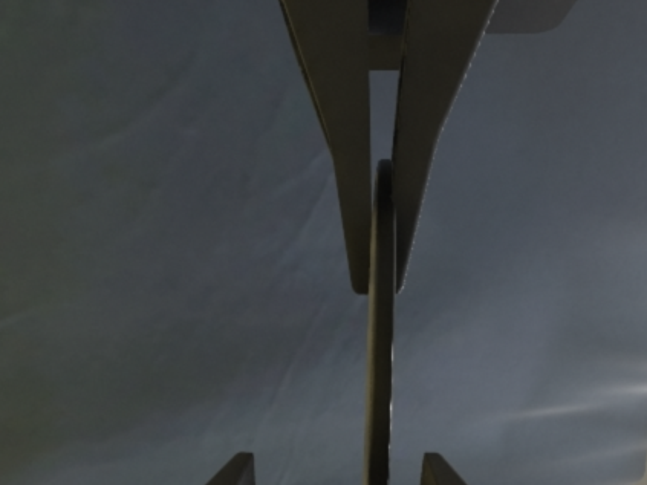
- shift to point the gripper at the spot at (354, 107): Right: 0.1 centimeters, up: 6.4 centimeters
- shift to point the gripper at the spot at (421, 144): Right: 1.4 centimeters, up: 5.7 centimeters
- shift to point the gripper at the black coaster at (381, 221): Right: 0.7 centimeters, up: 4.3 centimeters
